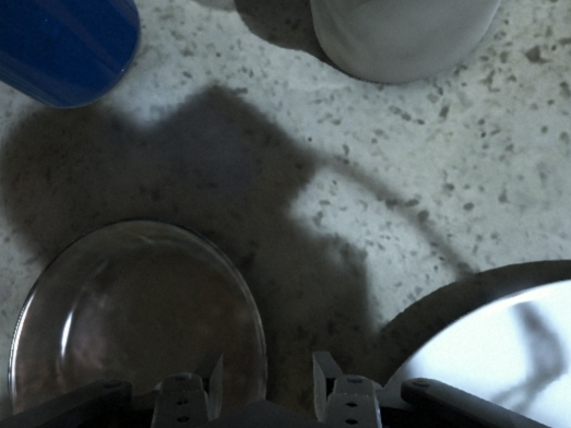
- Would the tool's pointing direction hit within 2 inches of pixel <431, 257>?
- no
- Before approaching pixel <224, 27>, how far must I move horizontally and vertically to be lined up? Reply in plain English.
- Approximately 1.1 inches to the left and 7.4 inches up.
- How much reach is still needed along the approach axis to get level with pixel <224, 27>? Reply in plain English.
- Pixel <224, 27> is 1.6 inches ahead.
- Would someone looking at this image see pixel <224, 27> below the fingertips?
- No.
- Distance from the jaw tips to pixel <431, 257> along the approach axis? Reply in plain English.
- 0.3 inches along the approach axis.
